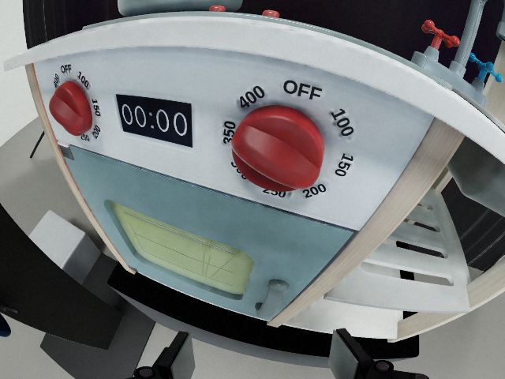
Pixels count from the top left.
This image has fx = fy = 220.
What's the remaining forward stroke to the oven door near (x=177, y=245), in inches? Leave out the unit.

3.1

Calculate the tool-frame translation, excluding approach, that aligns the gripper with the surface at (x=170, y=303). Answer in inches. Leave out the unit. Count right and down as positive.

[-5.7, 2.6]

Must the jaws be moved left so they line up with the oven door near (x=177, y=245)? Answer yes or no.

Yes

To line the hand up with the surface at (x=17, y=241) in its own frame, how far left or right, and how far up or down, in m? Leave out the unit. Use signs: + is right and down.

[-0.397, -0.027]

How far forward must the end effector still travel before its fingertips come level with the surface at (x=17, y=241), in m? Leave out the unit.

0.079

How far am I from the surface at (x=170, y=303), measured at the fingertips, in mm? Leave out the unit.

256

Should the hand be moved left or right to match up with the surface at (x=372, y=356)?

right

